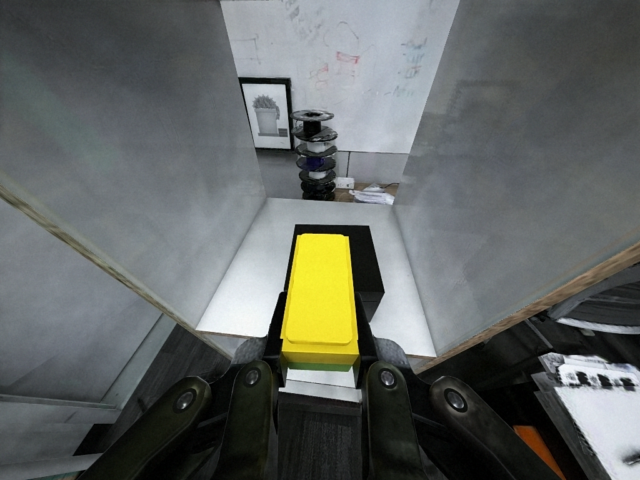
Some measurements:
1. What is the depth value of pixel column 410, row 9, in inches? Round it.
Measured from the camera, pixel column 410, row 9 is 28 inches away.
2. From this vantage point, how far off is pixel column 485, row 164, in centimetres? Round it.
Pixel column 485, row 164 lies at roughly 16 centimetres from the camera.
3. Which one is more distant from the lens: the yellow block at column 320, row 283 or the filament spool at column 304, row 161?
Checking the yellow block at column 320, row 283 against the filament spool at column 304, row 161, the farther from the camera turns out to be the filament spool.
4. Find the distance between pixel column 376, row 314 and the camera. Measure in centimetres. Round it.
From where the picture was taken, pixel column 376, row 314 is about 24 centimetres away.
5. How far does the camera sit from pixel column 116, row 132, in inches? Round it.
Pixel column 116, row 132 appears at a camera distance of 5 inches.
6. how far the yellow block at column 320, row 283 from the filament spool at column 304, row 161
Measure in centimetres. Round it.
A string stretched from the yellow block at column 320, row 283 to the filament spool at column 304, row 161 would measure 99 centimetres.
